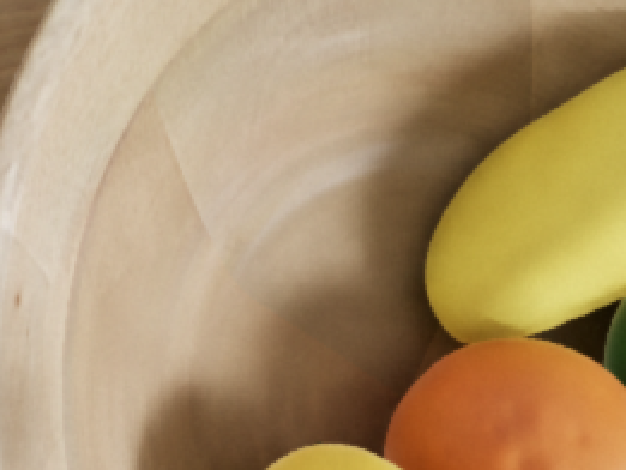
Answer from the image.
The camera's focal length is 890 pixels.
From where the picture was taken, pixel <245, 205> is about twenty-eight centimetres away.
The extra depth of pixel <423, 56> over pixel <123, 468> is eight centimetres.
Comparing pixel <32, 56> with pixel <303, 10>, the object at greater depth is pixel <303, 10>.
